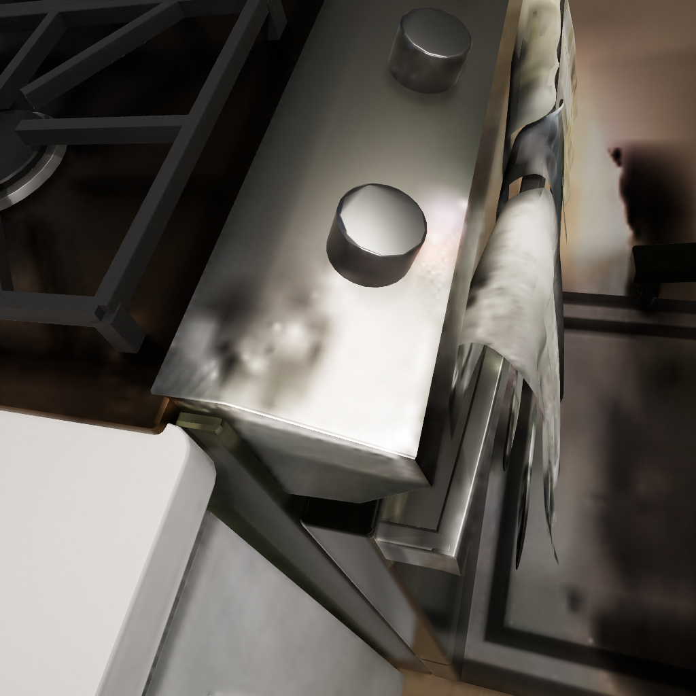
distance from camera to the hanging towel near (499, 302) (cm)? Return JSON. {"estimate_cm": 40.5}
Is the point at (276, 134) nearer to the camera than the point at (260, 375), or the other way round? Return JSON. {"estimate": "point at (260, 375)"}
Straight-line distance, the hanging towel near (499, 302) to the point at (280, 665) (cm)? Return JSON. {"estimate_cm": 27.8}
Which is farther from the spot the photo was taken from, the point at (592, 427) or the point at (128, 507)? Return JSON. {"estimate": "point at (592, 427)"}
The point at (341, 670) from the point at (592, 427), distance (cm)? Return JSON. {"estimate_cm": 76.1}
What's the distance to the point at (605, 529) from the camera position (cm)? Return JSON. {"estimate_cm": 106.9}
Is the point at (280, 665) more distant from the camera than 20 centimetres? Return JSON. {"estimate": true}
